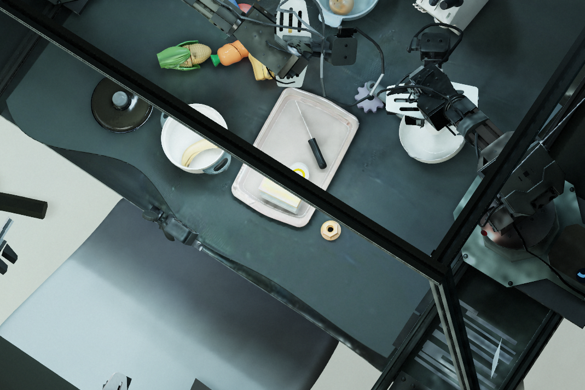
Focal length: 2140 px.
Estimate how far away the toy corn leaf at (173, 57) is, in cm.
374.5
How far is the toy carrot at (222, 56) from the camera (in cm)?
359.2
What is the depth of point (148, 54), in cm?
374.9
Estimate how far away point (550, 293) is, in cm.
352.8
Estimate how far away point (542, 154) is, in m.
3.128
